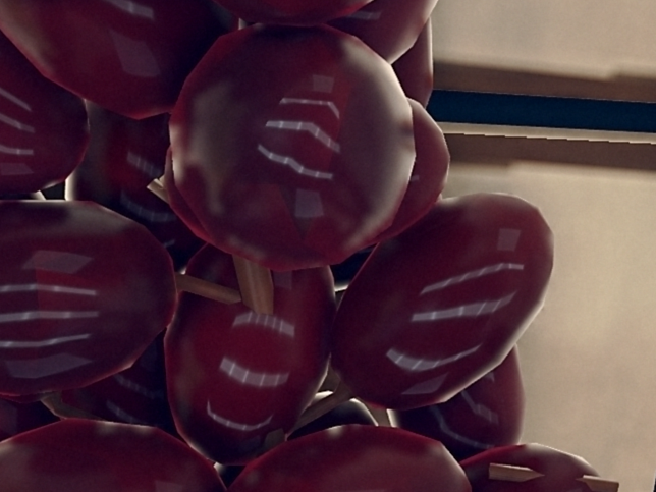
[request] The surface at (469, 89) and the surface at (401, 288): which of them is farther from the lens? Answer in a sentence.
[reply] The surface at (469, 89) is farther.
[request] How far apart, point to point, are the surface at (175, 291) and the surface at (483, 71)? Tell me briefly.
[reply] Somewhere around 56 mm.
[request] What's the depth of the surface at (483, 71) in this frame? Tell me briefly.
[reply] 130 mm from the camera.
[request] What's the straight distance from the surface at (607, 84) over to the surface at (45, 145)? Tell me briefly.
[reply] Best guess: 79 mm.
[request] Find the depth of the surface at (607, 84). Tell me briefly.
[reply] Approximately 135 mm.
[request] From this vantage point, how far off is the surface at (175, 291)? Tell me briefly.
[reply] Roughly 94 mm.
